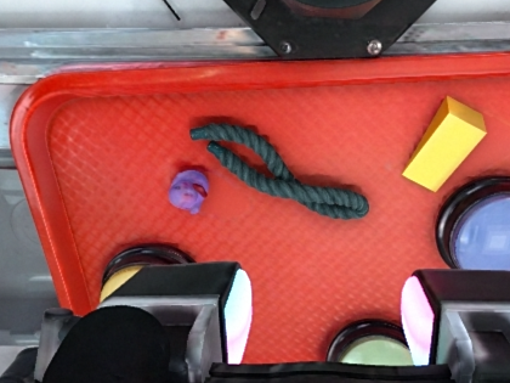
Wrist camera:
Input: Looking at the yellow wedge block, how wide is it (inches)? Digits only.
Output: 1.3
Input: Give me the direct distance from the dark green rope at (360,208) to the yellow wedge block at (436,144). (in inches) Digits only.
Output: 2.8
Input: Actual length of the yellow wedge block, please. (in inches) Digits only.
Output: 2.5
Input: Tell me the distance from the camera to the blue button at (493,219). (in inches) Digits only.
Output: 13.2
